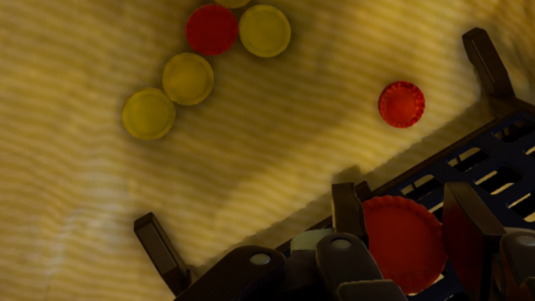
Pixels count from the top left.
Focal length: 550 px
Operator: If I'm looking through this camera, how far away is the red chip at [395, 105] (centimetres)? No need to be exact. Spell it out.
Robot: thirty-seven centimetres
